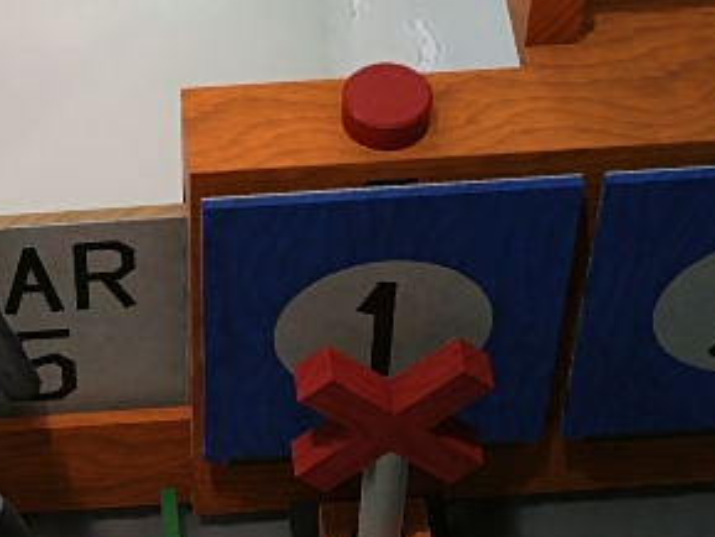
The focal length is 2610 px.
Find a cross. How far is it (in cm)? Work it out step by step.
Position in the image: (347, 439)
Opposite edges: (292, 460), (479, 446)
Apparent size = sqrt((479 - 292)^2 + (460 - 446)^2) = 188 px
Real size: about 5.4 cm
Depth = focal length * real size / apparent size = 2610 * 5.4 / 188 = 75.0 cm
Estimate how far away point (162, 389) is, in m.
0.78
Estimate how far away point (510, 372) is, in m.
0.76
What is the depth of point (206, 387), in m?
0.75
